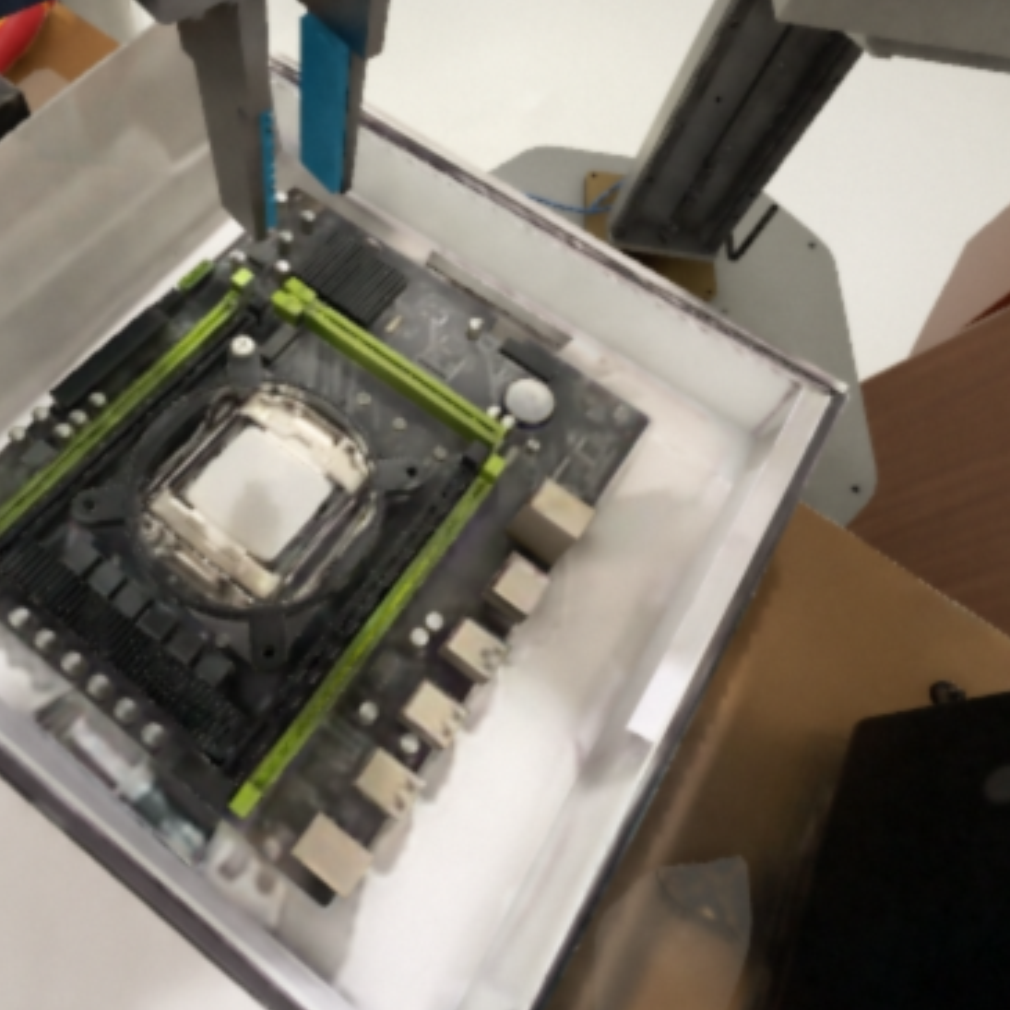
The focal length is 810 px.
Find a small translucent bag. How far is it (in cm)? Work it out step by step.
Position in the image: (682, 944)
Opposite edges: (594, 936), (749, 936)
Span in pixels = 749 - 594 = 155 px
True span ≈ 5.1 cm
Depth = focal length · true span / span in pixels = 810 · 5.1 / 155 = 26.7 cm
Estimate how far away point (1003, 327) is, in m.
1.13
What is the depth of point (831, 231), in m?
1.68
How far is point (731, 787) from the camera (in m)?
0.29
